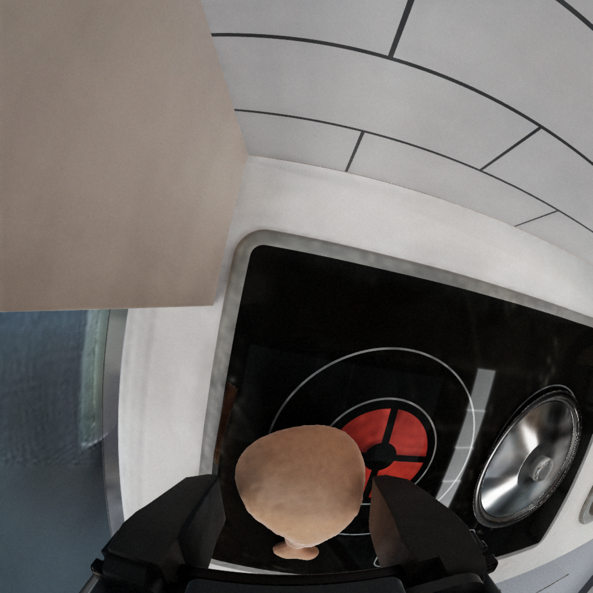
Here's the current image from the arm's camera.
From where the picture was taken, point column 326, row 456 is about 0.09 m away.
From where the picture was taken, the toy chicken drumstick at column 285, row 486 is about 0.08 m away.
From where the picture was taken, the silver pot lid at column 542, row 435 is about 0.12 m away.
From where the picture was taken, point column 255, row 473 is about 0.09 m away.
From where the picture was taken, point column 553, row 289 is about 0.13 m away.
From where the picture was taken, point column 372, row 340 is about 0.12 m away.
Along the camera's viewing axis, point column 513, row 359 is 0.12 m out.
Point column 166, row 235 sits 0.07 m from the camera.
